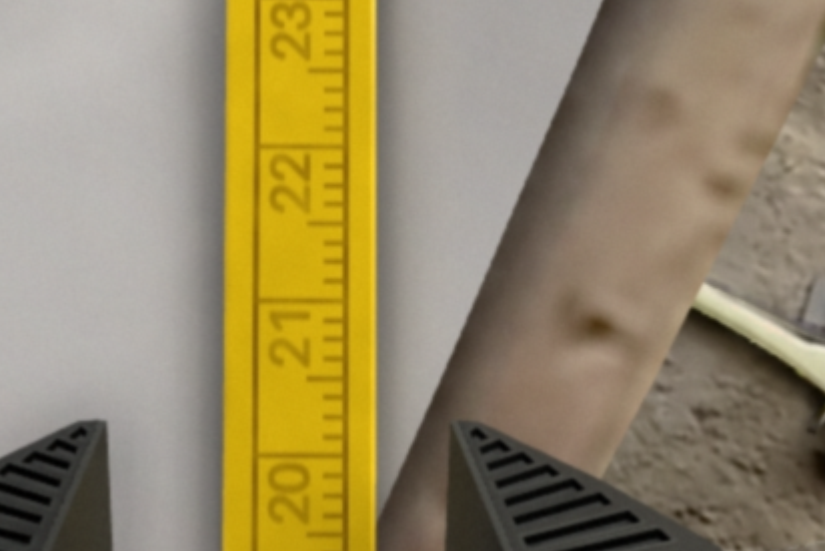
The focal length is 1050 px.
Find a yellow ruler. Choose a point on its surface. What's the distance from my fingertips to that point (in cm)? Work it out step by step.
Where the fingertips would meet: at (278, 493), depth ≈ 16.5 cm
Yellow ruler: at (309, 209), depth ≈ 17.6 cm
Forward = object depth − fingertip depth = 17.6 − 16.5 = 1.1 cm
Right of the fingertips ≈ 0.5 cm
Down from the fingertips ≈ -4.5 cm
Total distance = √(forward² + right² + down²) = √(1.1² + 0.5² + (-4.5)²) = 4.7 cm
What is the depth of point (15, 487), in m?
0.14
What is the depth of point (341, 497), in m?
0.17
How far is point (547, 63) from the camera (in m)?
0.18
